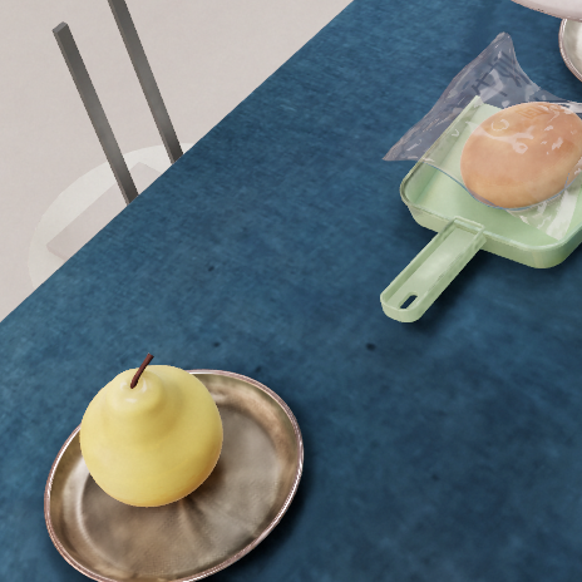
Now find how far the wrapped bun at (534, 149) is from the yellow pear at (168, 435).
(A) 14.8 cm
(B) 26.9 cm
(B)
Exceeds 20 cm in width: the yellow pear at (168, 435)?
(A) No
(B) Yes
(A)
